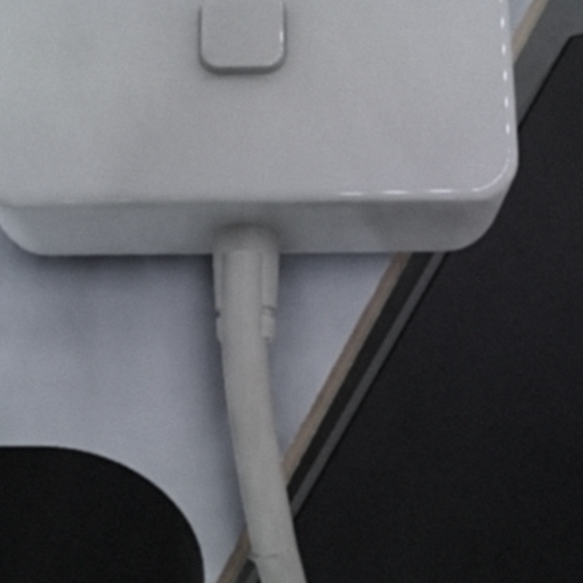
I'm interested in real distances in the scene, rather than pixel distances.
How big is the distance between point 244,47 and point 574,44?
1.950ft

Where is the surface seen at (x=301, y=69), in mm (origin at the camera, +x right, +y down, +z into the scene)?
(2, -34, 146)

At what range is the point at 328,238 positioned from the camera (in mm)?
158

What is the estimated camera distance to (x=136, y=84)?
0.145 m

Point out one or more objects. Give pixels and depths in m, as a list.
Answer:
- white power strip cord [258, 421]: 0.146 m

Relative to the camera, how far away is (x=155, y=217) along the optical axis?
5.78 inches

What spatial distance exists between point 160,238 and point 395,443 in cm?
49.0

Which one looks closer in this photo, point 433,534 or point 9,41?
point 9,41

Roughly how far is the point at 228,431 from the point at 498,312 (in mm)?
505

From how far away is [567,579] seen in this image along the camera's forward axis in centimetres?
61.1

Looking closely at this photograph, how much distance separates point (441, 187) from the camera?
142 mm

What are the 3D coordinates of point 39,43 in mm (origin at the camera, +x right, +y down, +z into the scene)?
(-40, -39, 146)

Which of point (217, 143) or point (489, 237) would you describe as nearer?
point (217, 143)

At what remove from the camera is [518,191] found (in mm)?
660

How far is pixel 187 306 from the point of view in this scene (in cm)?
16.6

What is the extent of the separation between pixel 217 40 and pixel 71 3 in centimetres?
2.5

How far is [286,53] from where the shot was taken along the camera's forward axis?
0.146m

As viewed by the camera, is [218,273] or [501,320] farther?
[501,320]
